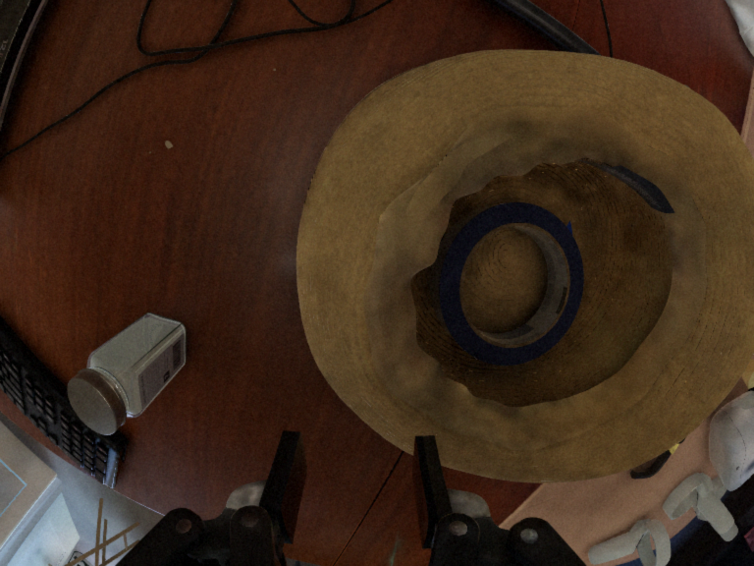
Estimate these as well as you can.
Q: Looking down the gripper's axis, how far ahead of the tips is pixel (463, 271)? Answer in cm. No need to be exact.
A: 10 centimetres.
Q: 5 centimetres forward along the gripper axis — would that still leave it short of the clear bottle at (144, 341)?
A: Yep.
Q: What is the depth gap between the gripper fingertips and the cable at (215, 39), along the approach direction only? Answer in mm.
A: 131 millimetres.
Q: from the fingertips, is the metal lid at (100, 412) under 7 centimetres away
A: Nope.
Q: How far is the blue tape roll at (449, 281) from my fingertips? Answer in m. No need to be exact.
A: 0.12 metres.
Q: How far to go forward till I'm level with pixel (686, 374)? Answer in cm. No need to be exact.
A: 3 centimetres.
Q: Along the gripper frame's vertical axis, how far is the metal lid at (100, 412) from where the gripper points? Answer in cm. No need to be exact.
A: Down by 2 centimetres.
